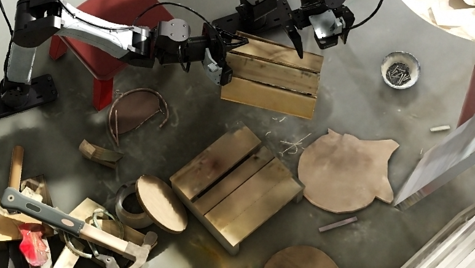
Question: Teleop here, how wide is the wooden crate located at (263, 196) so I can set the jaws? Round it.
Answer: 0.2 metres

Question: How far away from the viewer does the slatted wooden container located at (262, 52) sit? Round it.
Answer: 2.8 metres

